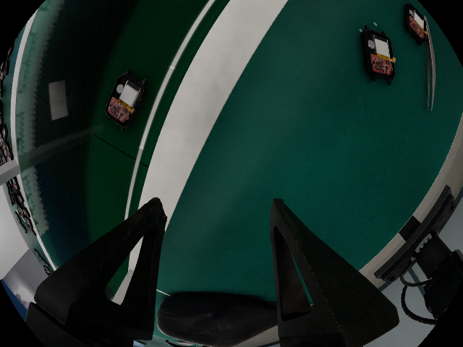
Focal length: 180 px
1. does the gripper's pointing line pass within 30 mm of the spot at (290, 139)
No.
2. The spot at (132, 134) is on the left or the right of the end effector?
left
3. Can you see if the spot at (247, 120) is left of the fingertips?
No.
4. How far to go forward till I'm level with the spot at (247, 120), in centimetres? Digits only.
7.1
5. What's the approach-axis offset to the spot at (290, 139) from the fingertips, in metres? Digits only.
0.065
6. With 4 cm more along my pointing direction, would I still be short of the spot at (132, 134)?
Yes.
